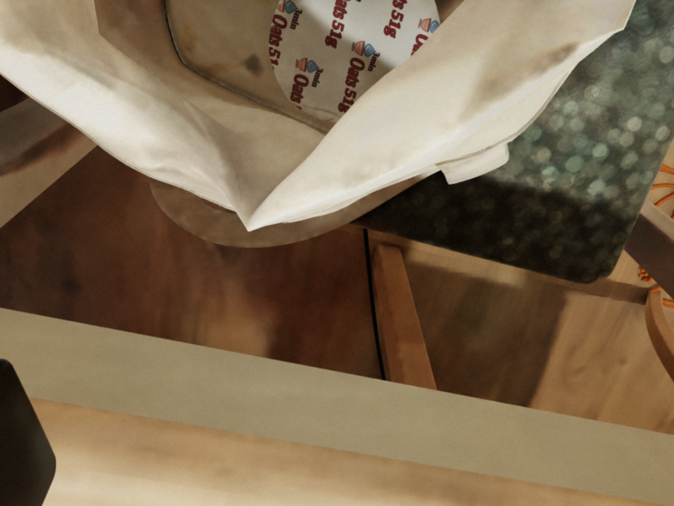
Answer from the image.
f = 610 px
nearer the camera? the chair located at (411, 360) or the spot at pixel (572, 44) spot at pixel (572, 44)
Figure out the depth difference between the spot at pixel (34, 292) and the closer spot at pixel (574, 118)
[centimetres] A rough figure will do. 59
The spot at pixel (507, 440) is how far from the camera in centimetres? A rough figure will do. 30
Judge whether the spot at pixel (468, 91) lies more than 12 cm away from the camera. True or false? True.
